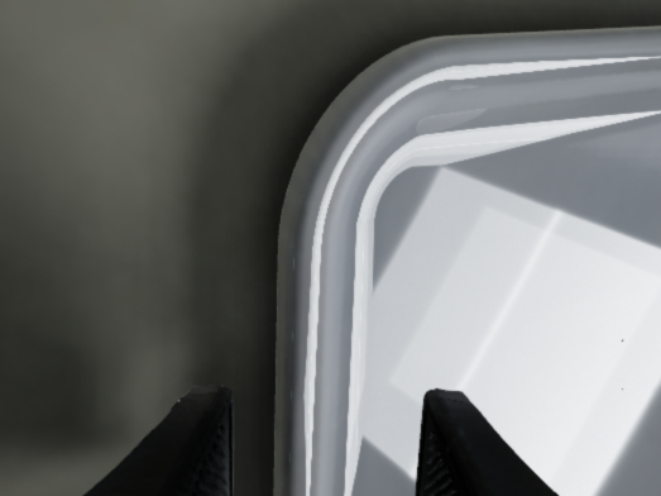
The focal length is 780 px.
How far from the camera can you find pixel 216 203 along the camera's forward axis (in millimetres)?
124

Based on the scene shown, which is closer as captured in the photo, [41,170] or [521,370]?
[41,170]

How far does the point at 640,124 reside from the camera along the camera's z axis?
17.9 centimetres

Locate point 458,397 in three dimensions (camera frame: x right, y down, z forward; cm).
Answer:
(1.9, 2.3, 11.8)

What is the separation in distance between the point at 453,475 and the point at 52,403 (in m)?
0.06

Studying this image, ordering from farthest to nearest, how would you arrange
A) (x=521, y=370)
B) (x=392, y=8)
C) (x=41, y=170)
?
(x=521, y=370)
(x=392, y=8)
(x=41, y=170)

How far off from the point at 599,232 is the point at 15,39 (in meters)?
0.14

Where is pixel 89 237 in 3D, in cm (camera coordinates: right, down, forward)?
(-3.5, -0.2, 11.4)

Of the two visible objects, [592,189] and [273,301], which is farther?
[592,189]

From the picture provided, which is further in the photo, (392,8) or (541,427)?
(541,427)

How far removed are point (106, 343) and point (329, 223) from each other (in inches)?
1.55

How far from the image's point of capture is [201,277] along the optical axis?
12.7 centimetres

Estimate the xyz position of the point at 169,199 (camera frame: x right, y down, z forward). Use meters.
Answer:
(-0.024, -0.007, 0.119)

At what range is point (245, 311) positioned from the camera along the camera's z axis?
0.14 metres

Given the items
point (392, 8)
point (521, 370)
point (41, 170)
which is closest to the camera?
point (41, 170)

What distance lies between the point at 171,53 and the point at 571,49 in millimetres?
73

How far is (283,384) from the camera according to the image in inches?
5.15

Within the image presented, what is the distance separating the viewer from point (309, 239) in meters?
0.12

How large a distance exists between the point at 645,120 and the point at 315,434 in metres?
0.11

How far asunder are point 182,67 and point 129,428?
59 millimetres

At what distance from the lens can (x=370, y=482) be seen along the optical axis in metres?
0.17

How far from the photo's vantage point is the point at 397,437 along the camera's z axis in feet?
0.54

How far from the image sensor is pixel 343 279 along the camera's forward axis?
0.457 ft
